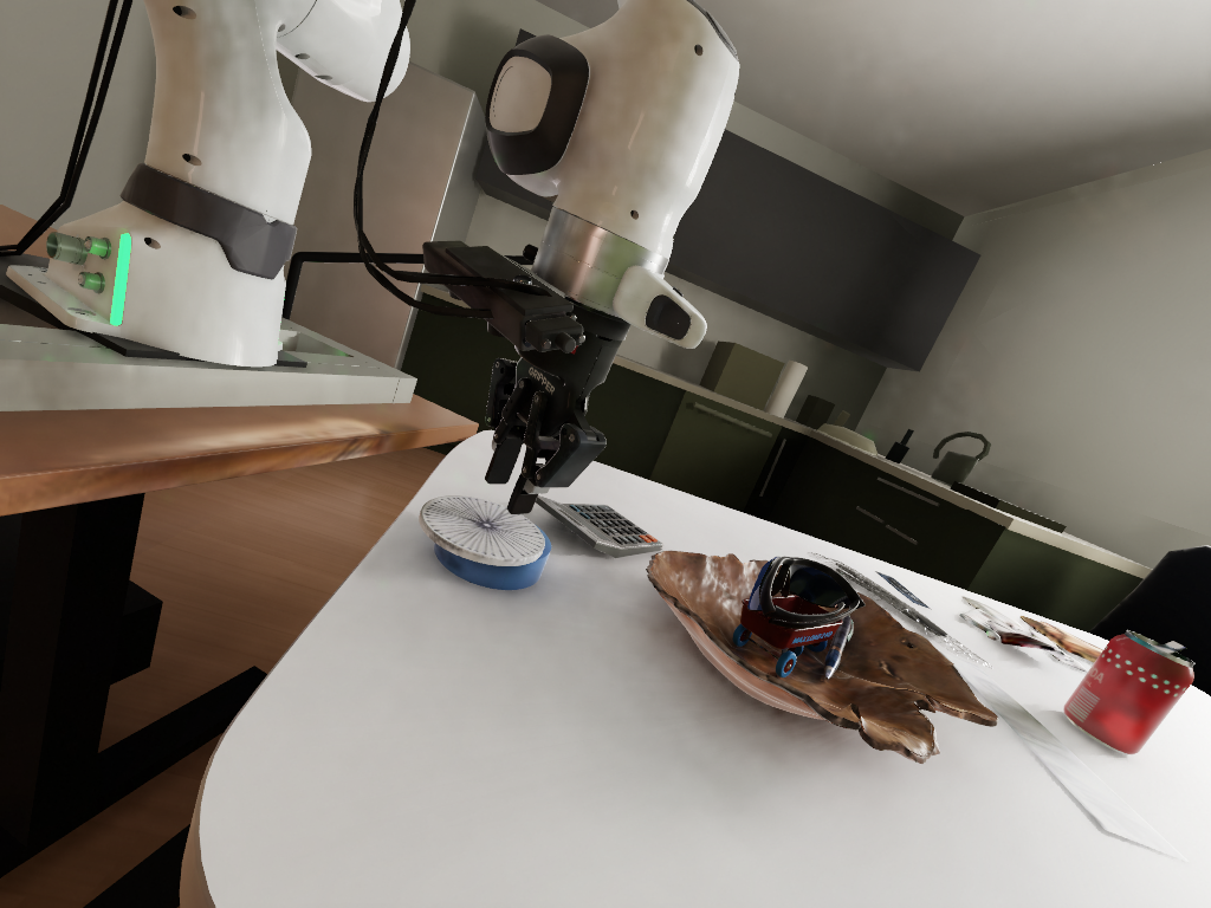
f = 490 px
I'm curious how long the red soda can is.
about 0.130 meters

How do the glasses and the grey calculator compare, which is closer to the camera?
the glasses

Need to know the nearer one: the dark sticks @ (872,588) or the white round coaster.
the white round coaster

